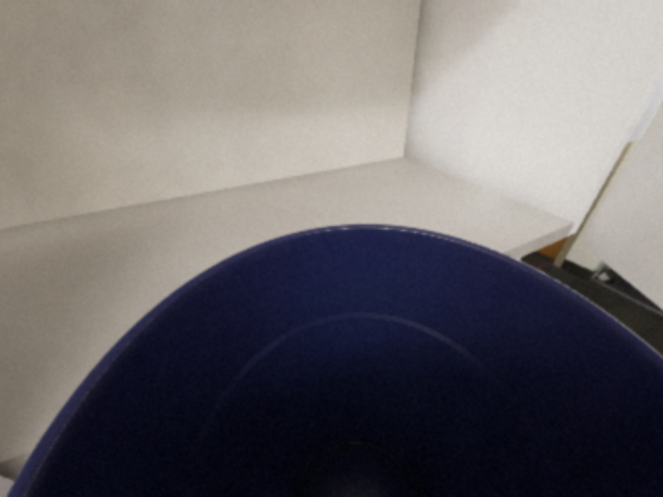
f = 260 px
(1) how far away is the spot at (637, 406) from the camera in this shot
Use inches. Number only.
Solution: 1.5
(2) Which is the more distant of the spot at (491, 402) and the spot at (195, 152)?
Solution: spot at (195, 152)
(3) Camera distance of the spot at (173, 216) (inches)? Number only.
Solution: 12.6
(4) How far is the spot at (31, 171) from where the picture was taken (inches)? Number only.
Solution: 11.7
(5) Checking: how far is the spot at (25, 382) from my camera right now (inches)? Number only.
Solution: 6.1
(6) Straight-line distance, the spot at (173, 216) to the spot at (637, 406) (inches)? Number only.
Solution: 14.6
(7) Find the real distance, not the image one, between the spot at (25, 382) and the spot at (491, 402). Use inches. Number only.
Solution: 9.2
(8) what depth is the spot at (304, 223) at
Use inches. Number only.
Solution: 11.6
